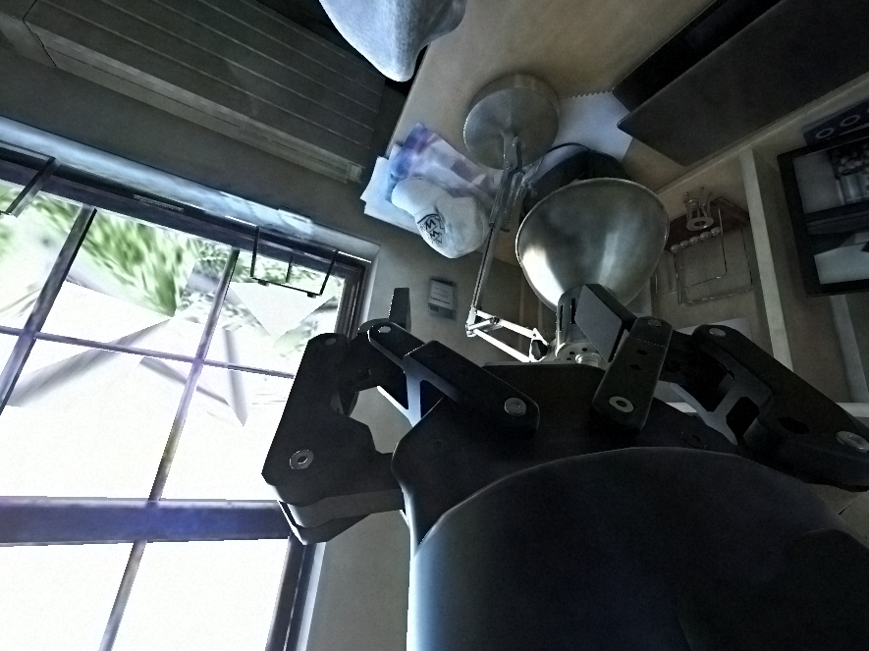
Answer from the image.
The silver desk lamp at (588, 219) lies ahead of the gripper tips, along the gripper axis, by 13.3 centimeters.
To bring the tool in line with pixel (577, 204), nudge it right.
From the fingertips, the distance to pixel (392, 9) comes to 31.4 centimeters.
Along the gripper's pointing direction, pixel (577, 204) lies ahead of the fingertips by 14.9 centimeters.
